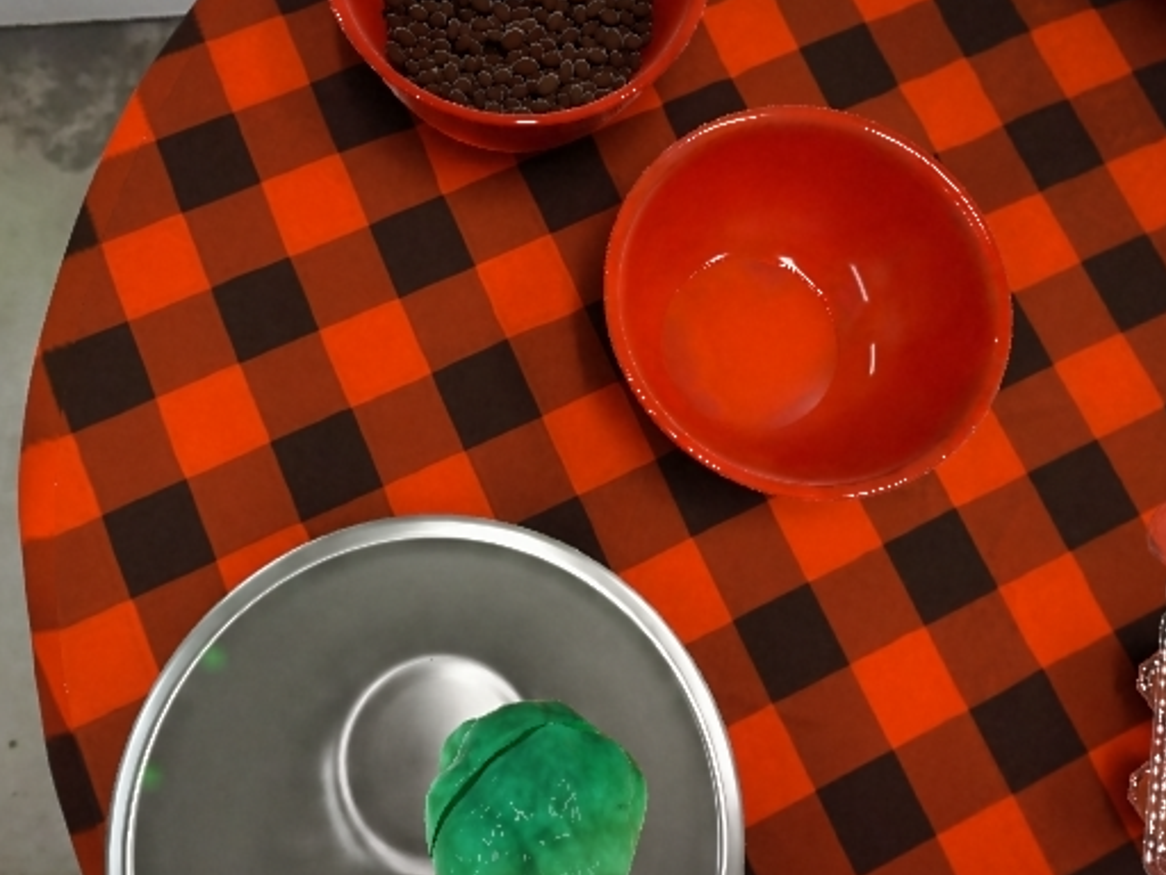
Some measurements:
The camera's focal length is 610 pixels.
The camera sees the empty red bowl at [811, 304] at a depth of 294 mm.
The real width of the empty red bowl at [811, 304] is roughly 162 mm.
